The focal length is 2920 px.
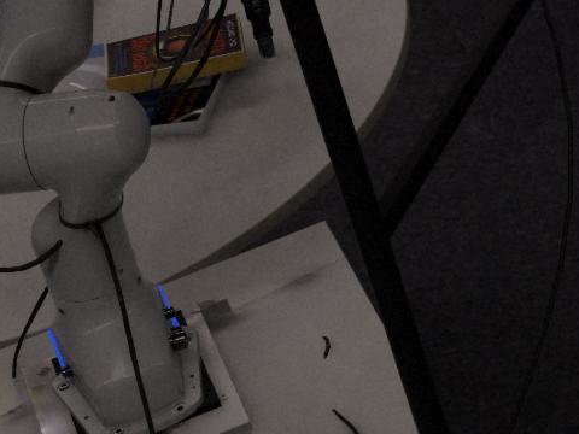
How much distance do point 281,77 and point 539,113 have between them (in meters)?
1.196

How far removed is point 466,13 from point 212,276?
194.3cm

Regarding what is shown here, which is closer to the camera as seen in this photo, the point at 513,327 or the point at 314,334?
the point at 314,334

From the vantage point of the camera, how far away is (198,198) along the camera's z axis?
3.888 m

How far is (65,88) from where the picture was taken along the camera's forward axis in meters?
4.204

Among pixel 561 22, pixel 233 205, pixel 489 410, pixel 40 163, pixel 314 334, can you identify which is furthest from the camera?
pixel 561 22

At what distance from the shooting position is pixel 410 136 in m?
5.225

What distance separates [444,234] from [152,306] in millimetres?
1557

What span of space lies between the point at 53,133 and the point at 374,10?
3.163 feet

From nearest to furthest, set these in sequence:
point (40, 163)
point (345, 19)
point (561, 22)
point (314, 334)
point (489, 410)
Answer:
point (40, 163), point (314, 334), point (345, 19), point (489, 410), point (561, 22)

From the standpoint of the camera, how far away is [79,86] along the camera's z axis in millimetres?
4127

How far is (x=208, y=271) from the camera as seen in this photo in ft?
12.110

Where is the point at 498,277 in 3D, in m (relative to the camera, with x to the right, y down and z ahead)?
(0.346, 0.101, 4.819)

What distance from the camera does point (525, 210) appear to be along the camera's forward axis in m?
4.955

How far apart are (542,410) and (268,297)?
101.4cm

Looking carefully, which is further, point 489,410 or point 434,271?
point 434,271

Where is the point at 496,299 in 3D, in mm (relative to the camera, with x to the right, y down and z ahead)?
(339, 135, 4773)

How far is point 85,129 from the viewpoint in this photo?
3286 millimetres

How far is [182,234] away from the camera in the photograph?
3.829 meters

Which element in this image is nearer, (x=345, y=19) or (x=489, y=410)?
(x=345, y=19)

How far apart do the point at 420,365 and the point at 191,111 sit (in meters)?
1.117

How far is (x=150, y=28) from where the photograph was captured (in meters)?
4.279

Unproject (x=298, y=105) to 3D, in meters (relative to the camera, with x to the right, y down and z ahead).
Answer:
(0.012, -0.153, 4.007)
